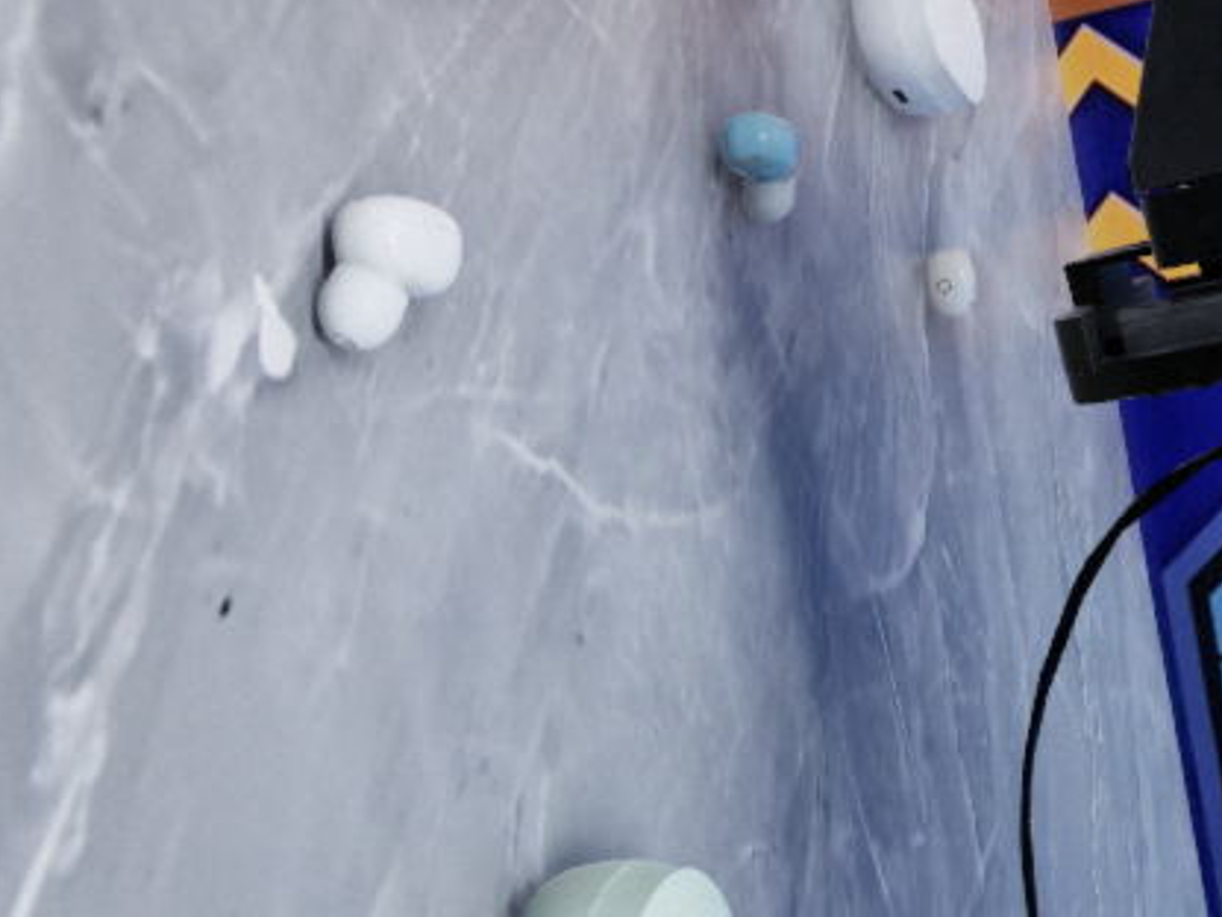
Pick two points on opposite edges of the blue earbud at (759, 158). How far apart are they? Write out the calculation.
Actual size ≈ 2.6 cm
Edges: (759, 111), (759, 220)
Size in pixels = 220 - 111 = 109 px
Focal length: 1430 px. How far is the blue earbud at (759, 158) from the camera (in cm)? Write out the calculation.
Depth = focal length · actual size / size in pixels = 1430 · 2.6 / 109 = 34.1 cm
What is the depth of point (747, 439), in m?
0.32
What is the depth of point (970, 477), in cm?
45.4
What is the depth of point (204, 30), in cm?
19.4
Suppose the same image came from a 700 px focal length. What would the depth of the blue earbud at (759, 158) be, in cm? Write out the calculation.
Depth = focal length · actual size / size in pixels = 700 · 2.6 / 109 = 16.7 cm
